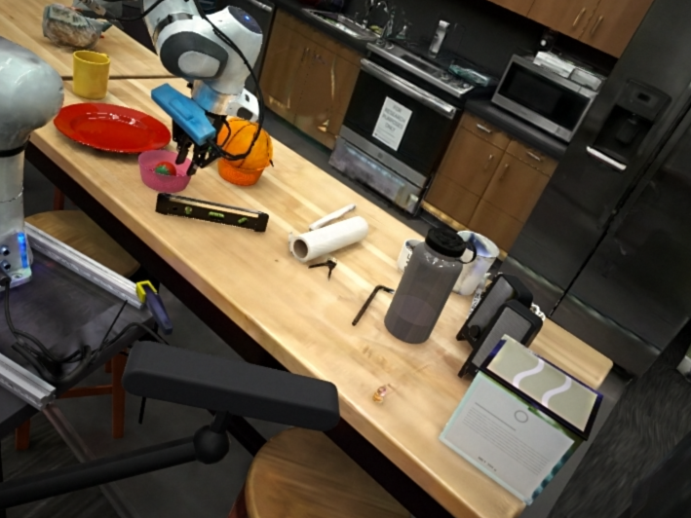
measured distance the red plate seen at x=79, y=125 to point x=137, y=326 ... 64.3 cm
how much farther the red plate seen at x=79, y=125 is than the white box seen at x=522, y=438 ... 55.5 cm
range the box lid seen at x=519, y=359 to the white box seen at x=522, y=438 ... 11.2 cm
